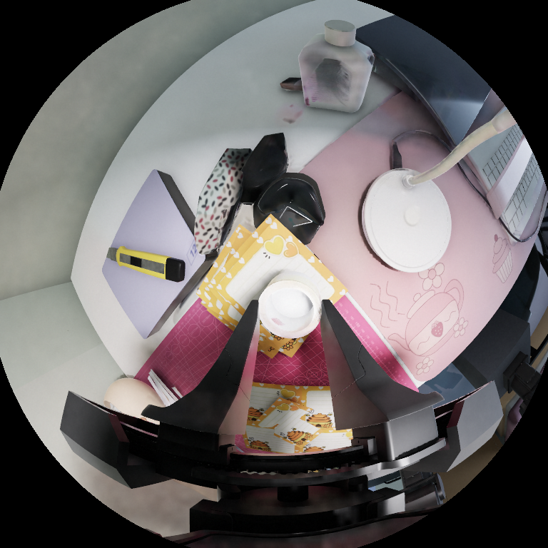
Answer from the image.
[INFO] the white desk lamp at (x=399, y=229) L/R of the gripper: right
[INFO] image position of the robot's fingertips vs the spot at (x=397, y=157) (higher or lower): lower
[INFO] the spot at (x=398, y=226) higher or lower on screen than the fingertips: higher
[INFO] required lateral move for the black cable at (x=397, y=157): right
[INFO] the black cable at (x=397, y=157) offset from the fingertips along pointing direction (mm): 112
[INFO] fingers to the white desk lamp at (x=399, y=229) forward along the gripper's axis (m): 0.064
